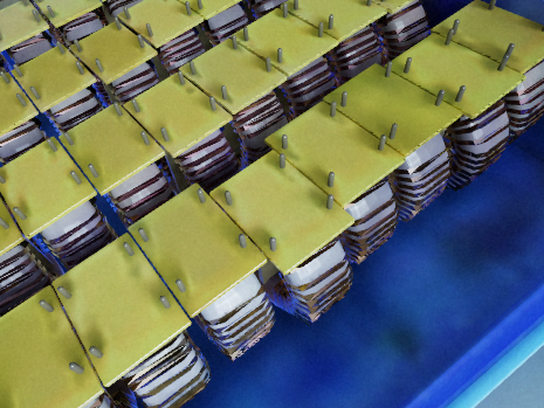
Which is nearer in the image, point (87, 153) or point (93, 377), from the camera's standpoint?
point (93, 377)

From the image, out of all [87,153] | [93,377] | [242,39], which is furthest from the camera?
[242,39]

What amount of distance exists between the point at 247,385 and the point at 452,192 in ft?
0.257

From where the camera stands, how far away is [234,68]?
0.368 ft

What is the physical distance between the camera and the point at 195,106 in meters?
0.105

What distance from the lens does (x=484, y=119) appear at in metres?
0.104

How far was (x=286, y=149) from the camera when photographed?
0.095m

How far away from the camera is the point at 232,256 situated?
3.18 inches

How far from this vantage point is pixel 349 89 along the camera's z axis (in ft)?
0.343

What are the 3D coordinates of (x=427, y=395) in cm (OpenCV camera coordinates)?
(2.4, 3.0, 6.9)

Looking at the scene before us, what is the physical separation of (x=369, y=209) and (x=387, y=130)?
0.018 metres

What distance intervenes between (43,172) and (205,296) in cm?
5.3

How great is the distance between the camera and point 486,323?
0.107 m

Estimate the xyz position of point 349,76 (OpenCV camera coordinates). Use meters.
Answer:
(0.022, -0.037, 0.126)

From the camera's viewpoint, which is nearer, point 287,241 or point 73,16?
point 287,241

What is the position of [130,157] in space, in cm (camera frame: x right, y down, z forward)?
(-3.4, -1.1, 9.6)

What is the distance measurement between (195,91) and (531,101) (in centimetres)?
8.3

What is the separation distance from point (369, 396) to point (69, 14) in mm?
144

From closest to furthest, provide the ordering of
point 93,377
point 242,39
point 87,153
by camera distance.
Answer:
point 93,377, point 87,153, point 242,39

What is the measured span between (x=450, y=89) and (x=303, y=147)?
0.037m

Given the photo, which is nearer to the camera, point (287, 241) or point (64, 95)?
point (287, 241)

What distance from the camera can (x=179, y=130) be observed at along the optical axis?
0.330ft

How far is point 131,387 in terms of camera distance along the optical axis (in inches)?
2.92
